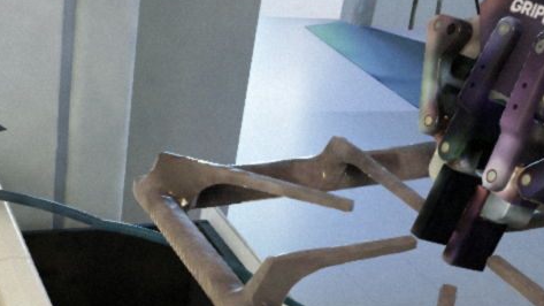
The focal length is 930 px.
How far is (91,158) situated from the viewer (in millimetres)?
1179

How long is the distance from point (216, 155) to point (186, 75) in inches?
9.36

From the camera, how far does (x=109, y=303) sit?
1.24m

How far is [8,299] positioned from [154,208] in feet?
0.55

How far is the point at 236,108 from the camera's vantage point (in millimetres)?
2304

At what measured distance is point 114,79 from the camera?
1149 mm

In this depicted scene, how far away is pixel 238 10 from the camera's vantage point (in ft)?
7.22

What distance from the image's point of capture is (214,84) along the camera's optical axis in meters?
2.25

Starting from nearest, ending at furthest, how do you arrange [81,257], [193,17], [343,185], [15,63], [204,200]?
[204,200]
[343,185]
[15,63]
[81,257]
[193,17]

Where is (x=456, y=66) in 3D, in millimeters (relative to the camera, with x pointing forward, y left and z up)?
(463, -91, 43)

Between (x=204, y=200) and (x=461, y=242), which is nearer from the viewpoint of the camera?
(x=461, y=242)

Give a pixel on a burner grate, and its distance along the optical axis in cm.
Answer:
(266, 290), 38.9 cm

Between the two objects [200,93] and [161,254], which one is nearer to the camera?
[161,254]

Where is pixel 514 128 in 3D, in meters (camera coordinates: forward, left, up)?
(0.392, -0.101, 0.010)

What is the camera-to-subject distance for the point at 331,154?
0.53 metres

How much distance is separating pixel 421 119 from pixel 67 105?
768 mm

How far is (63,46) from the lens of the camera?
1109 mm

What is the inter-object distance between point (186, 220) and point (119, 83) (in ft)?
2.38
